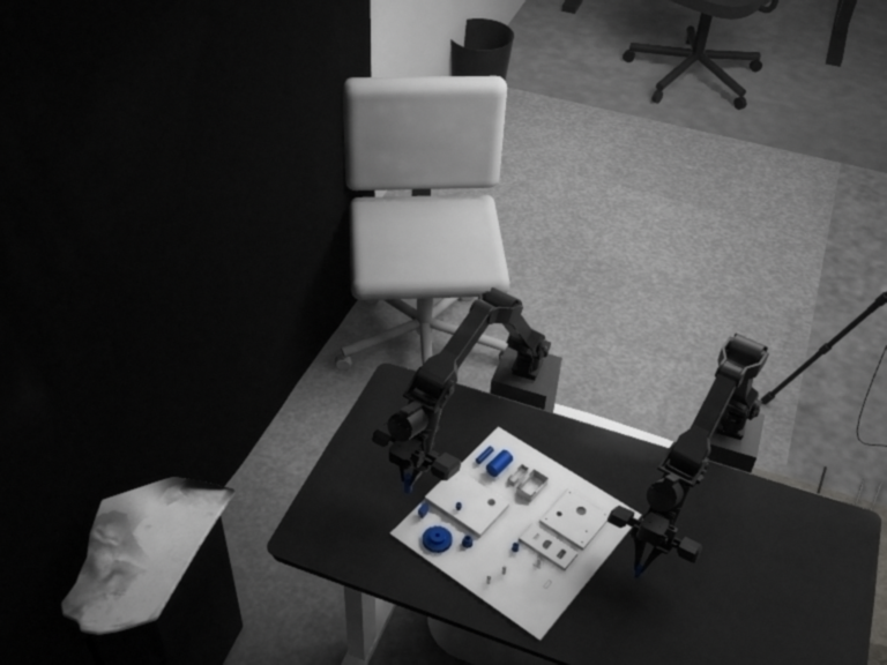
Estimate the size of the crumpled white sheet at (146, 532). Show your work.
Physical size ≈ 43.8 cm
Edge pixels: (84, 632), (180, 478)
Size in the image = sqrt((180 - 84)^2 + (632 - 478)^2) = 181 px
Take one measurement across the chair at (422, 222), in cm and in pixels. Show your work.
Physical size ≈ 98.0 cm
Edge pixels: (422, 77), (422, 361)
Size in the image = 361 - 77 = 284 px
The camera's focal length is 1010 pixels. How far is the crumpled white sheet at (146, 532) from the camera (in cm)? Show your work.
Depth = focal length * physical size / size in the image = 1010 * 43.8 / 181 = 244.4 cm
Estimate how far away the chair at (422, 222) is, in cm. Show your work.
Depth = focal length * physical size / size in the image = 1010 * 98.0 / 284 = 348.5 cm
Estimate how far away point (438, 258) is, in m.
3.318
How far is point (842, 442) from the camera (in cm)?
349.4
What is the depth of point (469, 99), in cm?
326.6
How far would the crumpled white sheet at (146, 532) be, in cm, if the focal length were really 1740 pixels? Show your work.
Depth = focal length * physical size / size in the image = 1740 * 43.8 / 181 = 421.1 cm
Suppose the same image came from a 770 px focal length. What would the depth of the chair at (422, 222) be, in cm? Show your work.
Depth = focal length * physical size / size in the image = 770 * 98.0 / 284 = 265.7 cm
